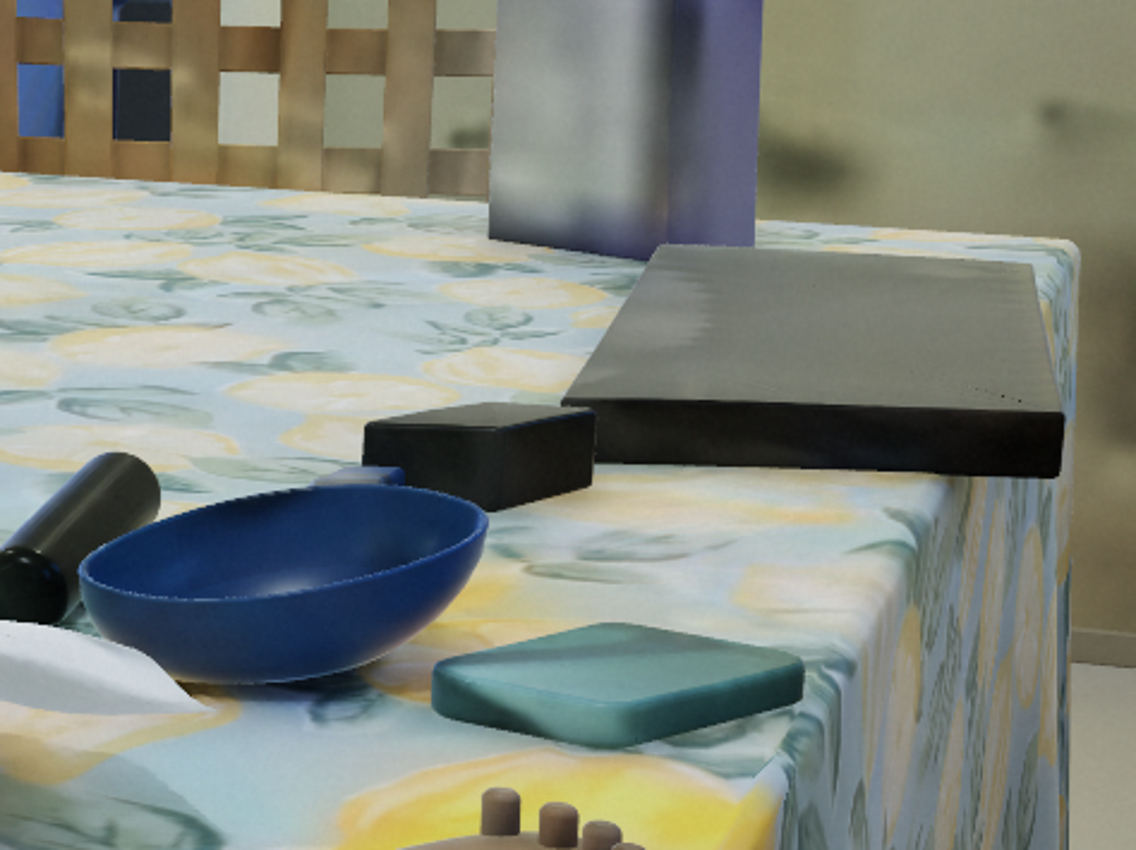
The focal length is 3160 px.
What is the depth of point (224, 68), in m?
1.752
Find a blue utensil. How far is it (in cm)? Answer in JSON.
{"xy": [279, 606], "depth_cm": 69.3}
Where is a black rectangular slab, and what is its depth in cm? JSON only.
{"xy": [729, 374], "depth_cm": 99.4}
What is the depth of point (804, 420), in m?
0.947
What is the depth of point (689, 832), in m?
0.623
